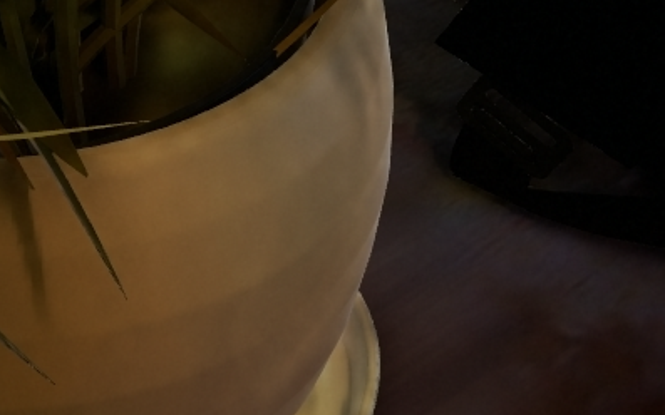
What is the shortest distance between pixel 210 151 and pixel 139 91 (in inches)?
1.75

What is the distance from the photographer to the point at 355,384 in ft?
1.493

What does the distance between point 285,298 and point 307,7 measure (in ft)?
0.217

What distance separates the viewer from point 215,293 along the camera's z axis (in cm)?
31.6

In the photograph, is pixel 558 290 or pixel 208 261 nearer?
pixel 208 261

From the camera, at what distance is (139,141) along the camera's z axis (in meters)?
0.298

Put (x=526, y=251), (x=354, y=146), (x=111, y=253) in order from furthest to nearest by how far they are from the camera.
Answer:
(x=526, y=251) > (x=354, y=146) > (x=111, y=253)

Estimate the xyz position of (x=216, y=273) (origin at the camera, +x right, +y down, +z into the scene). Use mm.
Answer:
(-24, 14, 314)

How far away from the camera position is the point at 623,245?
516 mm

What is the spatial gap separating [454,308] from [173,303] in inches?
7.64

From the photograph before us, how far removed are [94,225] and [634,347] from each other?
0.773ft

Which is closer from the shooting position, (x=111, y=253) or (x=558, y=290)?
(x=111, y=253)

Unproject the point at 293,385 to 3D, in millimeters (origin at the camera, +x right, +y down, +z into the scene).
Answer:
(-10, 45, 382)

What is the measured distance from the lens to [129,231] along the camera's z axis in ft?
0.991

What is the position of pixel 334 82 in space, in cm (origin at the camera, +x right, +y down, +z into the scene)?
(0.0, -2.6, 32.0)

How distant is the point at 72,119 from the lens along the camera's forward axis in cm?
32.1

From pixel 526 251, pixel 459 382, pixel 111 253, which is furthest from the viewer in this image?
pixel 526 251

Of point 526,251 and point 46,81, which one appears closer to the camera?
point 46,81

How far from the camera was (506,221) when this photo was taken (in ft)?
1.718

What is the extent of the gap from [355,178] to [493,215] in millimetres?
197

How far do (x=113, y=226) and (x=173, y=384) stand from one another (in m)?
0.047

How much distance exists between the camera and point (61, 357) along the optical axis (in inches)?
12.51

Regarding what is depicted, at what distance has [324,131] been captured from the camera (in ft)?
1.045
